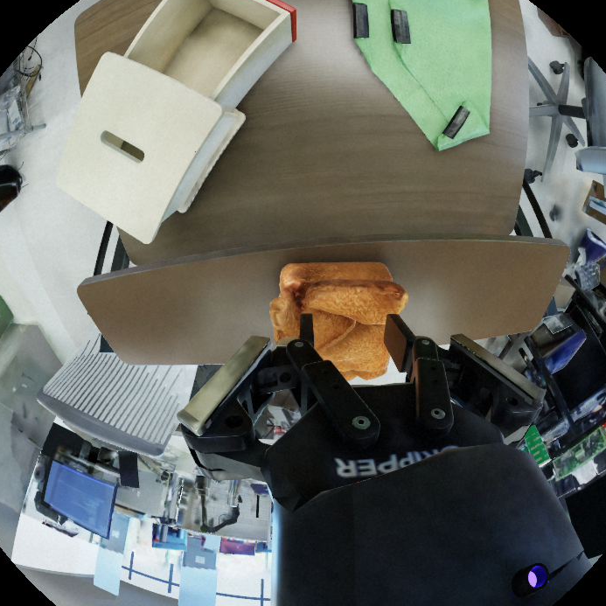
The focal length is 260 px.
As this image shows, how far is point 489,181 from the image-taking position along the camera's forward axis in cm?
28.7

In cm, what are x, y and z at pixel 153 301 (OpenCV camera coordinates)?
(-16.2, -0.3, 25.6)

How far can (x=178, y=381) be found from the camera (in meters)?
0.768

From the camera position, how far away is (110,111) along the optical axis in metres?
0.148

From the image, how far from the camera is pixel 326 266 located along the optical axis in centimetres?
22.0

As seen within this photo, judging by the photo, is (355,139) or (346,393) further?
(355,139)

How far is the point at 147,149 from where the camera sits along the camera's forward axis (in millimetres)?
177

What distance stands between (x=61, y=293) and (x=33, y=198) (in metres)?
0.647

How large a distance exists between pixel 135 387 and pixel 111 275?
0.533 meters

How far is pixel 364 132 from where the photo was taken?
0.869 ft

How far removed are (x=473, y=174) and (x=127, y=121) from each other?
0.408m

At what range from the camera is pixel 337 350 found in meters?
0.212

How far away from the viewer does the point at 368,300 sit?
0.191m

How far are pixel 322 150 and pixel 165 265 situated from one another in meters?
0.218

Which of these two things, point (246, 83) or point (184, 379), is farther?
point (184, 379)

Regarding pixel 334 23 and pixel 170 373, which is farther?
pixel 170 373

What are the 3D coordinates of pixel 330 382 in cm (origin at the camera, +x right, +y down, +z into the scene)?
(0.9, 2.8, 8.9)
